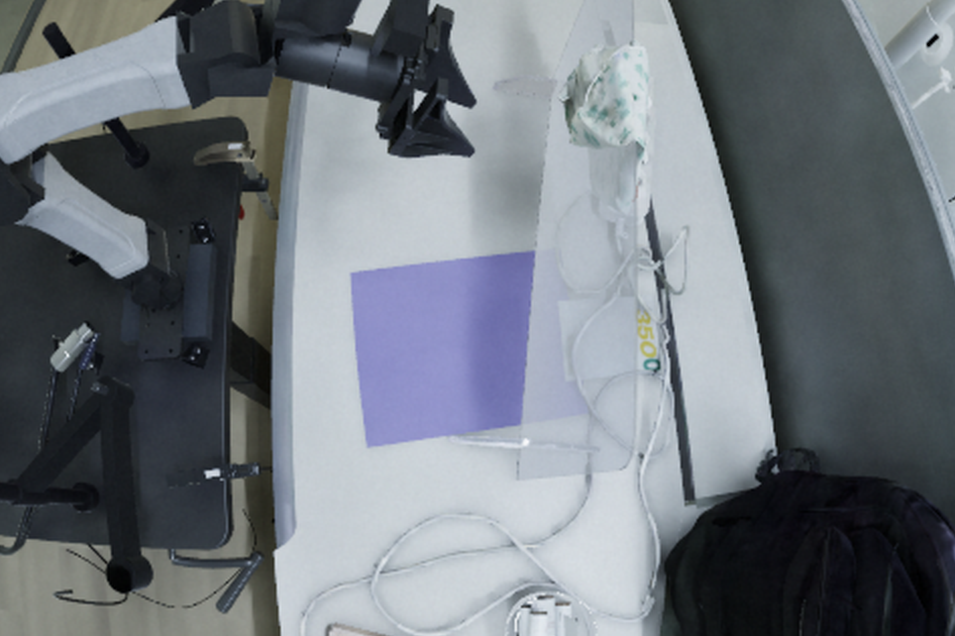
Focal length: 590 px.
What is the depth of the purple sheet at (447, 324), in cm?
87.1
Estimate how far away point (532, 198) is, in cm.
93.3
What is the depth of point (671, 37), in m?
1.090
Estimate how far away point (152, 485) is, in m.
0.709
